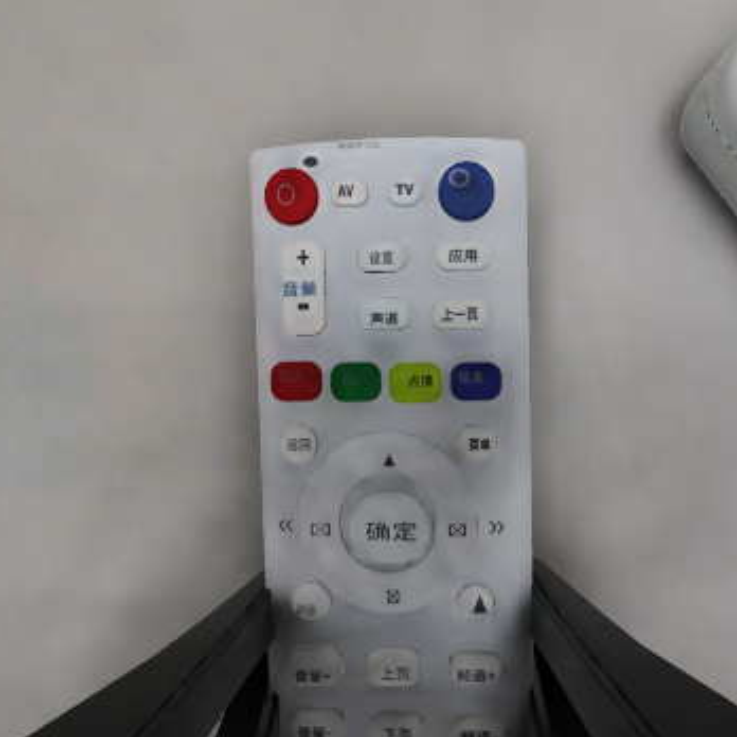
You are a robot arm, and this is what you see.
What distance separates pixel x=263, y=342 from the long white remote at x=356, y=574 in mm? Number only. -> 44
Next, the distance between pixel x=589, y=181 and pixel x=303, y=680. I need it in mm. Number only. -> 115
What distance is there between pixel x=581, y=589 and pixel x=524, y=210 in mm? Number only. -> 82
Looking at this photo, what's the depth of the long white remote at x=356, y=574 in mm? Number only. -> 76
Report the point-to-point distance between pixel x=149, y=111 and pixel x=445, y=543. I need it in mm. Number only. -> 112
Which is closer to where the photo was taken from, pixel x=149, y=111 or pixel x=524, y=210? -> pixel x=524, y=210
